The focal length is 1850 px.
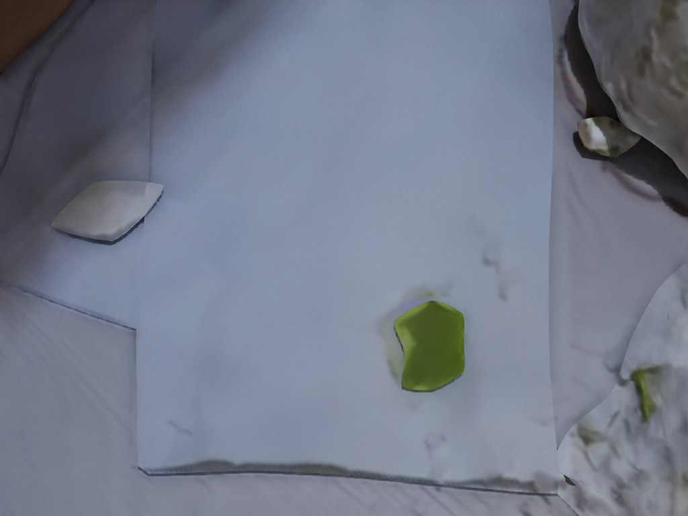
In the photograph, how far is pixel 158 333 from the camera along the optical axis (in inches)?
22.44

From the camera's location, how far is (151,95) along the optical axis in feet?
1.972

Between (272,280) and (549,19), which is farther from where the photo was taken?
(549,19)

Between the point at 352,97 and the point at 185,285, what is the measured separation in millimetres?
88

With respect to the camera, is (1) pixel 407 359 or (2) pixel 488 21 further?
(2) pixel 488 21

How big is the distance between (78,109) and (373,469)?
0.151 m

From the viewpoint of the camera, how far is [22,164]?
0.586m

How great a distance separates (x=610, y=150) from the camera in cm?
61.4

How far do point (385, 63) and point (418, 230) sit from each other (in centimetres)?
6.1

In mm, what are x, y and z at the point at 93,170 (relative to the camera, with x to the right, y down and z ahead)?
(-80, -28, 589)

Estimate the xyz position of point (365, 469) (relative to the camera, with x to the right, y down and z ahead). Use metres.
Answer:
(0.007, 0.064, 0.562)

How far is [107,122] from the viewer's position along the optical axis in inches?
23.49

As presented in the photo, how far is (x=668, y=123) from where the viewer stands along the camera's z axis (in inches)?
22.57

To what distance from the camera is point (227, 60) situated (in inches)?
24.01

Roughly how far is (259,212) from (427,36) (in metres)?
0.088

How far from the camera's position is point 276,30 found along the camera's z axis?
24.27 inches

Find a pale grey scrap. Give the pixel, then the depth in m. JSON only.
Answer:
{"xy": [111, 205], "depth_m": 0.580}

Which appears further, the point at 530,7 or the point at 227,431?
the point at 530,7
